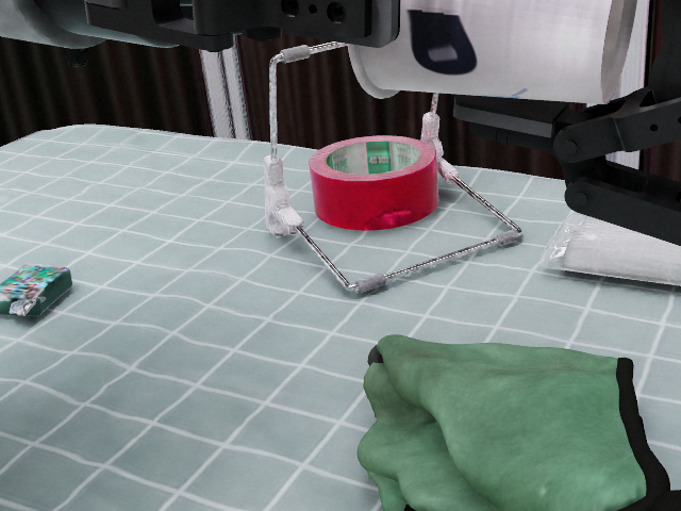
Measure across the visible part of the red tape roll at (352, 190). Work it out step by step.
Actual size ≈ 10.0 cm
Edges: (311, 187), (437, 178)
Size in pixels = sqrt((437 - 311)^2 + (187 - 178)^2) = 126 px
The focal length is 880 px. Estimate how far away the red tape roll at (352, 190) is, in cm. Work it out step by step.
Depth = focal length * actual size / size in pixels = 880 * 10.0 / 126 = 69.8 cm
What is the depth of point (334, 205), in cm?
68.8
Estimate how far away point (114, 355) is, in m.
0.547
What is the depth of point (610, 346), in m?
0.528
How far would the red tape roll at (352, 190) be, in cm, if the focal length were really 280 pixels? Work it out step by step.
Depth = focal length * actual size / size in pixels = 280 * 10.0 / 126 = 22.2 cm
